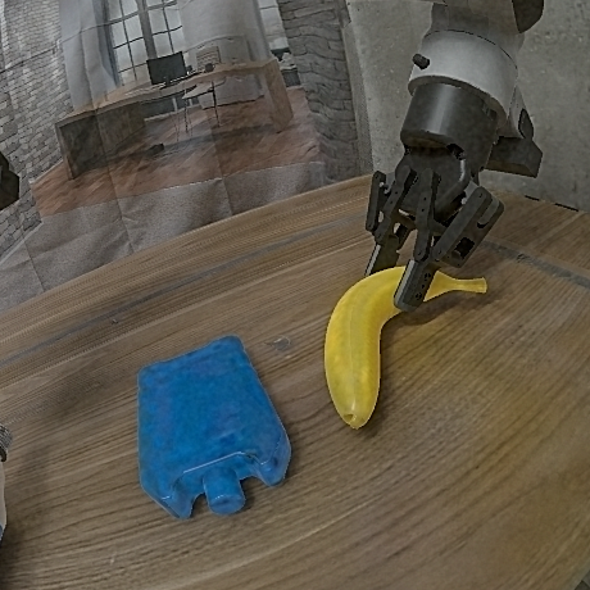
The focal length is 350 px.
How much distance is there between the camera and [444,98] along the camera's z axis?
0.673 feet

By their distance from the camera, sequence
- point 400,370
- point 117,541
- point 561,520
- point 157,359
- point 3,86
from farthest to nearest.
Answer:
point 3,86 > point 157,359 > point 400,370 > point 117,541 > point 561,520

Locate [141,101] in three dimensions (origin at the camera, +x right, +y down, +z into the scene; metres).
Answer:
(-0.300, -0.383, 0.562)

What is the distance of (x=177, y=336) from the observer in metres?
0.329

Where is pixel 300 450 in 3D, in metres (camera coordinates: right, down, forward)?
(0.004, 0.092, 0.189)

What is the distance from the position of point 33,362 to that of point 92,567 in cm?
30.9

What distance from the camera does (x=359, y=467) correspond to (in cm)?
17.1

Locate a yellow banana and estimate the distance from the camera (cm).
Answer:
(357, 376), 18.4 cm

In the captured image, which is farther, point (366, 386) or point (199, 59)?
point (199, 59)

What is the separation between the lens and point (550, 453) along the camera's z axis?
0.458 feet

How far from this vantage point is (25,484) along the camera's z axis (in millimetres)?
179

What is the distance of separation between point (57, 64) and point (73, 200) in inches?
11.46

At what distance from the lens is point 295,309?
32.9cm

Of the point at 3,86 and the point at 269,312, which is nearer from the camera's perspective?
the point at 269,312

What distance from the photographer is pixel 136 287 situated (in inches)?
18.50

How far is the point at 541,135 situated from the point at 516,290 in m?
0.339

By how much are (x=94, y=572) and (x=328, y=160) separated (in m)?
0.842

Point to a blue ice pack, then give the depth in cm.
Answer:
(203,412), 19.9 cm

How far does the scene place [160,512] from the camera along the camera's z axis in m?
0.162
